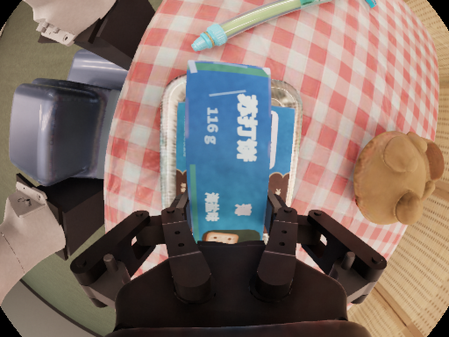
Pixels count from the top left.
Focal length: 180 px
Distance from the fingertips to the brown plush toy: 23.1 cm.
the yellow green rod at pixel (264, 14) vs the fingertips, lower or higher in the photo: Higher.
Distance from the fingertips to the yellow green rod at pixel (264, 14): 24.5 cm.
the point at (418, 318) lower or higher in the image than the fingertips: Lower.
